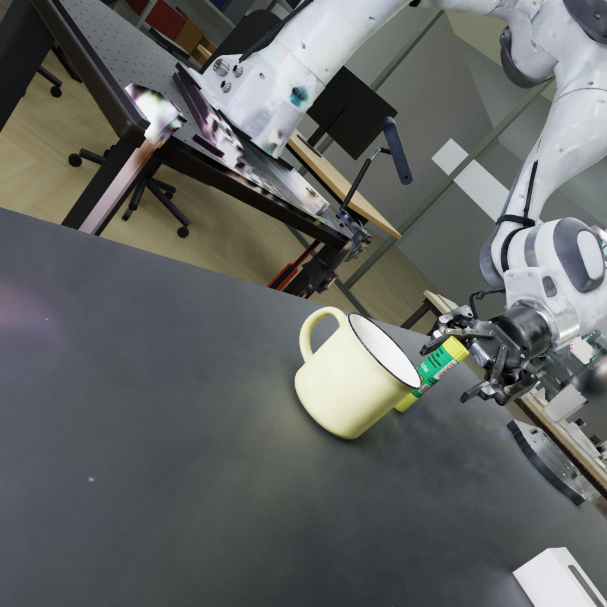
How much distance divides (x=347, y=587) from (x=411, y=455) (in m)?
0.253

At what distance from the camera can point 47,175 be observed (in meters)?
2.059

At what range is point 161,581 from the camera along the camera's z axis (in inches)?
9.11

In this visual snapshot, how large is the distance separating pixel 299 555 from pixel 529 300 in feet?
1.757

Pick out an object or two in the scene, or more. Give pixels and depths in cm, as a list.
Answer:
- silver metal plate (536, 447): 97.5 cm
- yellow mug (367, 354): 42.2 cm
- green glue stick (451, 355): 59.7 cm

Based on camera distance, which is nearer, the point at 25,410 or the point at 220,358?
the point at 25,410

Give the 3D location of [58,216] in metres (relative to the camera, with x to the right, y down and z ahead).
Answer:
(-0.928, -0.330, 1.881)

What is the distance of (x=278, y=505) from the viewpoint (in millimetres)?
331

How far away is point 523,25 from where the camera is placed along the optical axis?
835mm

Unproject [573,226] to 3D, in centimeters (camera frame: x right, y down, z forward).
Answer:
(38.6, -11.0, 70.8)

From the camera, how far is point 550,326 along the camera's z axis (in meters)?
0.685

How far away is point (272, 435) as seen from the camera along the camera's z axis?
388mm

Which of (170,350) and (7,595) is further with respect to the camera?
(170,350)

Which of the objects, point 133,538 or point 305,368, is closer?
point 133,538

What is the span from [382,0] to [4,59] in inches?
25.17

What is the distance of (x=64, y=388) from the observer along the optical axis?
276mm

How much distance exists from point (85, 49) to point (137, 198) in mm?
1690

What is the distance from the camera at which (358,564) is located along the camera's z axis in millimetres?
344
